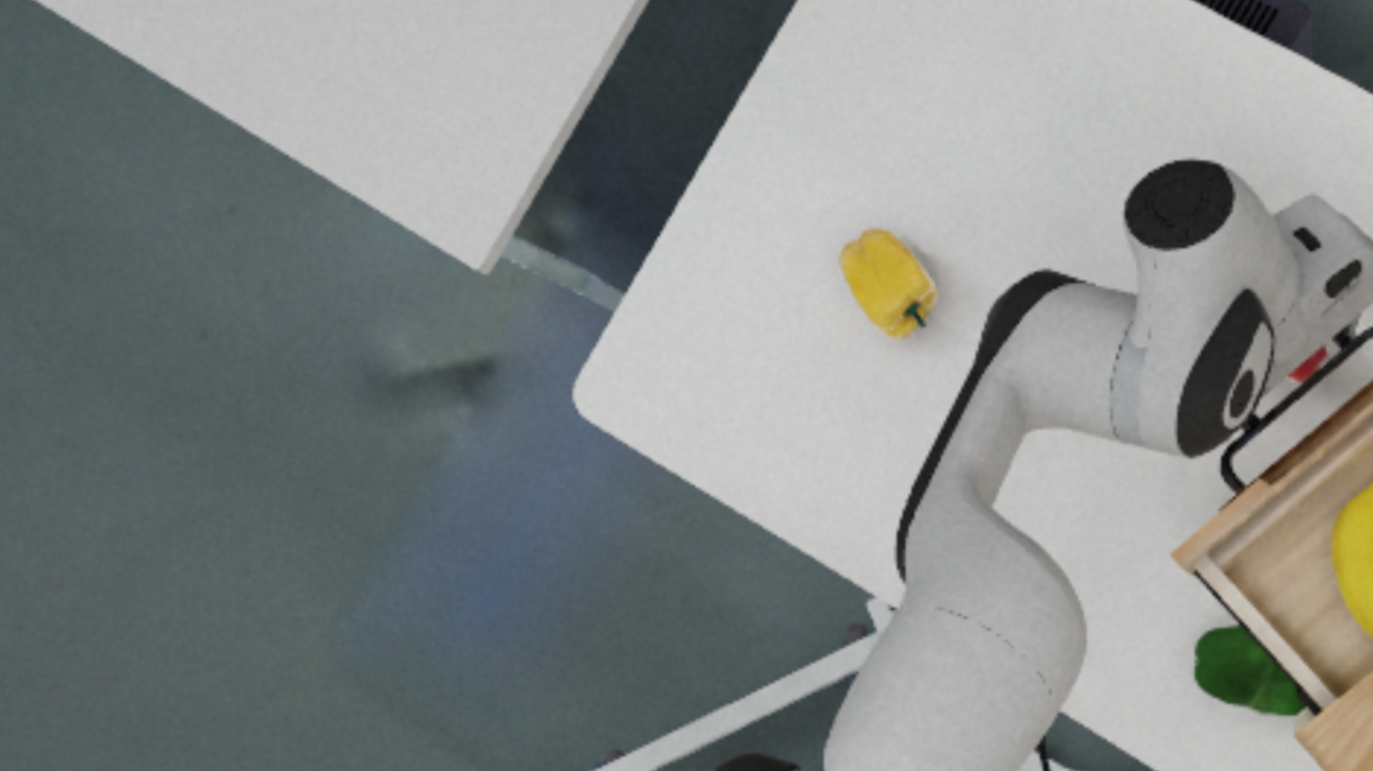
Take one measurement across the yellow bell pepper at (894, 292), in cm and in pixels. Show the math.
True size ≈ 9.6 cm
Opposite edges: (855, 239), (920, 326)
Size in pixels = sqrt((920 - 855)^2 + (326 - 239)^2) = 109 px
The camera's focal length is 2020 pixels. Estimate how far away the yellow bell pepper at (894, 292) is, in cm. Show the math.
Depth = focal length * true size / size in pixels = 2020 * 9.6 / 109 = 177.9 cm
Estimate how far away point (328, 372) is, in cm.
274.5
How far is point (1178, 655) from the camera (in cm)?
175.6
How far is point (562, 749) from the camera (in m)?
2.65
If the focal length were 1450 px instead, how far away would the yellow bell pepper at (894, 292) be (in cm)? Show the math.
Depth = focal length * true size / size in pixels = 1450 * 9.6 / 109 = 127.7 cm
